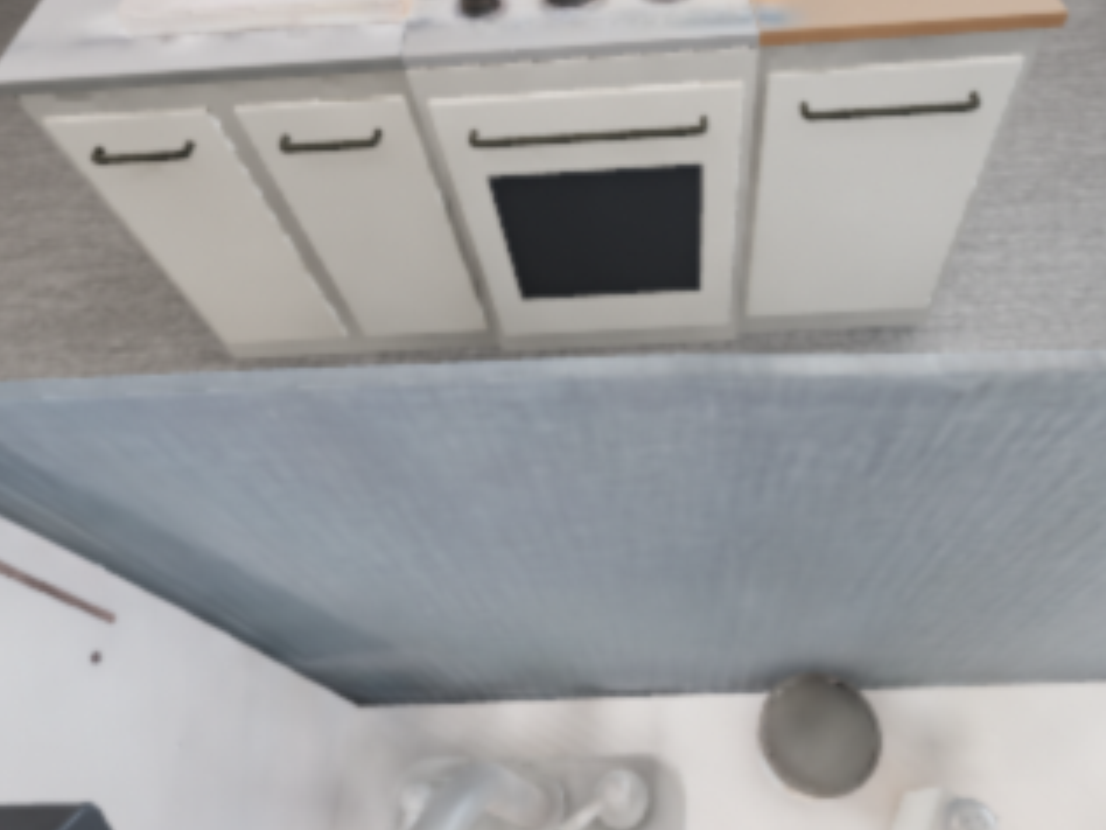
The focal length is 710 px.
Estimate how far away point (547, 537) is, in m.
0.25
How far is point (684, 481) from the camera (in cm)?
21.4
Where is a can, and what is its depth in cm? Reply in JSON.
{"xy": [799, 740], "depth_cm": 37.1}
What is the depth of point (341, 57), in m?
0.79
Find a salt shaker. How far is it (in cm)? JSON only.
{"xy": [925, 807], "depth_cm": 34.0}
